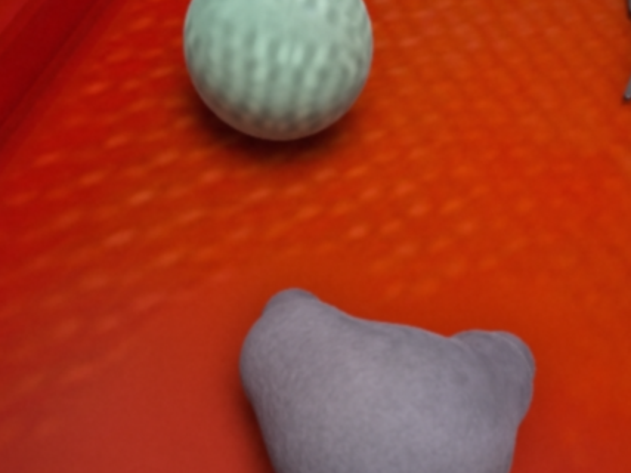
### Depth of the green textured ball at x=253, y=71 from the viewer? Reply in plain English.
It's about 16.5 cm away.

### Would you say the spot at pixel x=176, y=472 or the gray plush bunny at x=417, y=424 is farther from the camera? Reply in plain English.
Farther: the spot at pixel x=176, y=472

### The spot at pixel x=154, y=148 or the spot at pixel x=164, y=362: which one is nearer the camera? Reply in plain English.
Should be the spot at pixel x=164, y=362.

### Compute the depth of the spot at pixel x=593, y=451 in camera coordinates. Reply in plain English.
I'd estimate 16.1 cm.

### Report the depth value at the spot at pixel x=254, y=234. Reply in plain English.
Approximately 18.1 cm.

